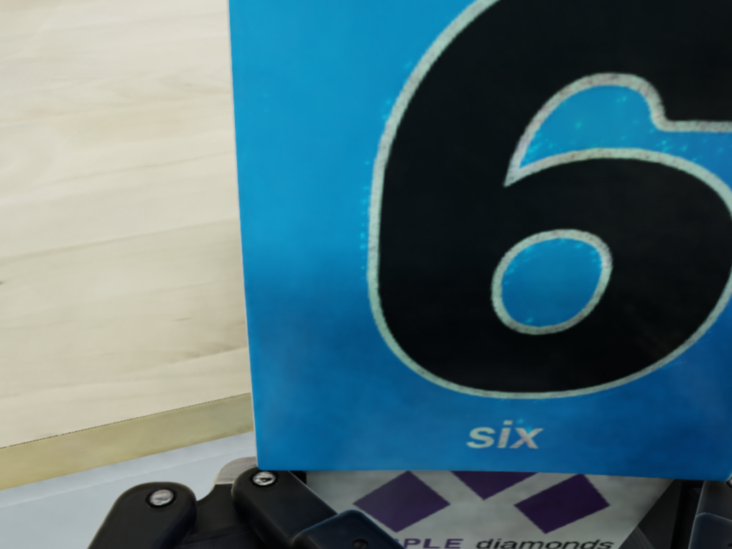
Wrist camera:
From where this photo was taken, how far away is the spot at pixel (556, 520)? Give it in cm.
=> 13.4
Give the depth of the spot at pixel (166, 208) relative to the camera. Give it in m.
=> 0.312
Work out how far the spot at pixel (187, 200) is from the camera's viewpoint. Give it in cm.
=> 31.7
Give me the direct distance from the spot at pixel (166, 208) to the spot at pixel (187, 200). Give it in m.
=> 0.012
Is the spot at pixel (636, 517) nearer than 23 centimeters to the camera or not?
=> yes
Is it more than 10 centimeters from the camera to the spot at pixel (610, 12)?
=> no
